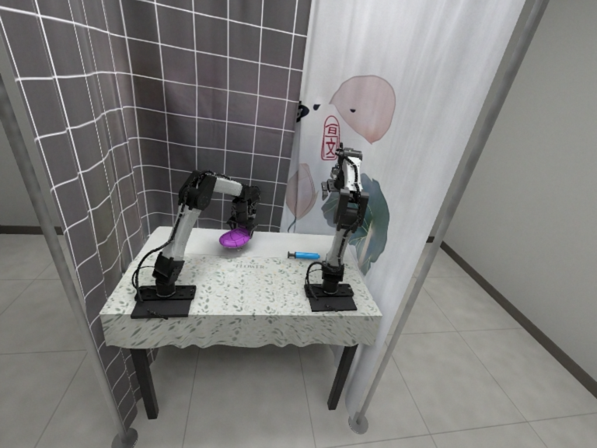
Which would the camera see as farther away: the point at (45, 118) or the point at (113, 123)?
the point at (113, 123)
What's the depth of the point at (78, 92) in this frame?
around 74.9 cm
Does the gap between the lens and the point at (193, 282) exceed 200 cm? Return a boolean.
false
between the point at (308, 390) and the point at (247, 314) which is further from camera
the point at (308, 390)
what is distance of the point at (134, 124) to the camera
around 116.9 cm
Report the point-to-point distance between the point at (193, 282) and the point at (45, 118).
around 68.1 cm
